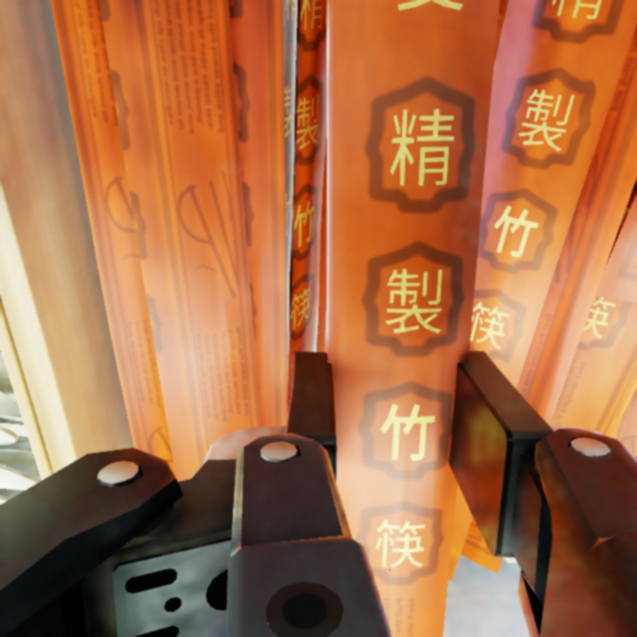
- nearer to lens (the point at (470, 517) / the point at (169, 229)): The point at (169, 229)
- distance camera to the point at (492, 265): 145 mm
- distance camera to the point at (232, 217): 140 mm
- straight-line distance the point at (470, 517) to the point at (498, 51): 138 mm
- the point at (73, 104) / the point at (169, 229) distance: 35 mm
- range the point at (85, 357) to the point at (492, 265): 112 mm
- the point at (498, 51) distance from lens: 128 mm
